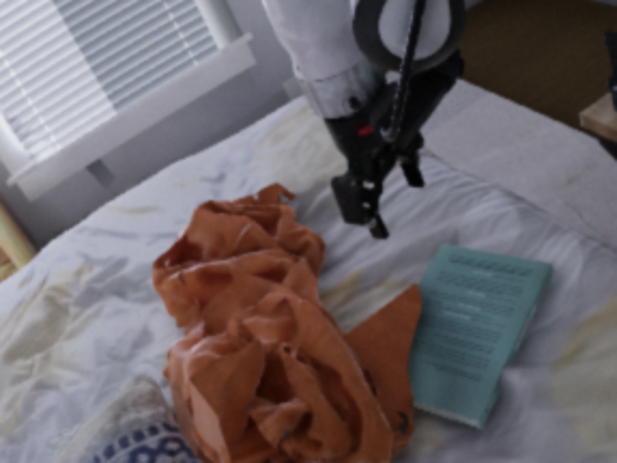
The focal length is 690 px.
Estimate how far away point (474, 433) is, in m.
0.736
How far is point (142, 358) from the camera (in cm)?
102.1
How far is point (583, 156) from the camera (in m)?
2.077
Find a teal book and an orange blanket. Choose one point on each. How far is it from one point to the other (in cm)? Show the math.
Teal book: at (493, 287), depth ≈ 85.0 cm
Orange blanket: at (319, 399), depth ≈ 67.5 cm
Offset in the image plane ≈ 22.7 cm
Depth offset = 85.0 − 67.5 = 17.5 cm
Total distance = √(offset in the image plane² + depth offset²) = √(22.7² + 17.5²) = 28.7 cm
